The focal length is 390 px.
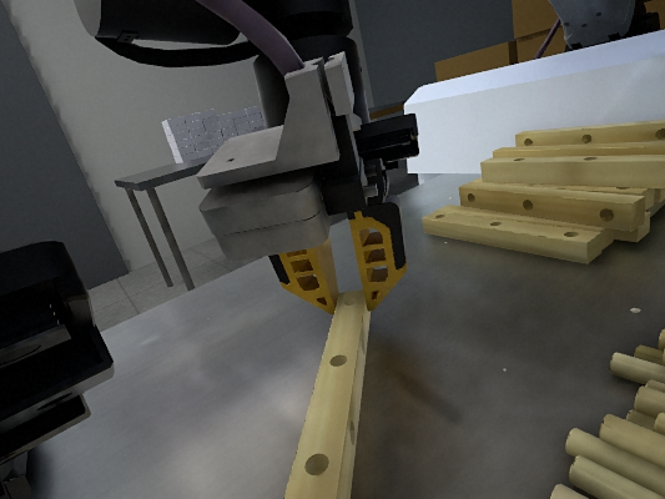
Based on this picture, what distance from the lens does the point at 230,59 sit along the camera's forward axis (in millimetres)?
198

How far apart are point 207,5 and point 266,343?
18.9 cm

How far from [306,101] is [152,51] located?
4.56 inches

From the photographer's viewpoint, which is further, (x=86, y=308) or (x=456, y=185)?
(x=456, y=185)

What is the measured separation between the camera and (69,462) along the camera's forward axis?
0.190m

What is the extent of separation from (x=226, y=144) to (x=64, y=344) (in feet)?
0.354

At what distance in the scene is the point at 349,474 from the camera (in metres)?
0.132

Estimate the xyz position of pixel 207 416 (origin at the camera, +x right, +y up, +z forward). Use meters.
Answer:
(-0.064, -0.085, 0.197)

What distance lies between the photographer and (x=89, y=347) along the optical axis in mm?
74

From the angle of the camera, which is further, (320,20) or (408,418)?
(320,20)

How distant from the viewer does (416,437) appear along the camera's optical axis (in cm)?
15.6

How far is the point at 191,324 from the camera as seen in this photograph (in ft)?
0.973

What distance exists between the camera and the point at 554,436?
0.143 meters

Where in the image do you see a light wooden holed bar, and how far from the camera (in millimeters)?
(321, 467), 133 millimeters

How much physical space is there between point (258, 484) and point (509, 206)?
26.3 centimetres

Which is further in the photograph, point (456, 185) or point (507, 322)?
point (456, 185)

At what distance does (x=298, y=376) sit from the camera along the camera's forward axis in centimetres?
21.0

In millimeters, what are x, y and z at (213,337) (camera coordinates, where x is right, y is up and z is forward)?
(-83, -62, 271)
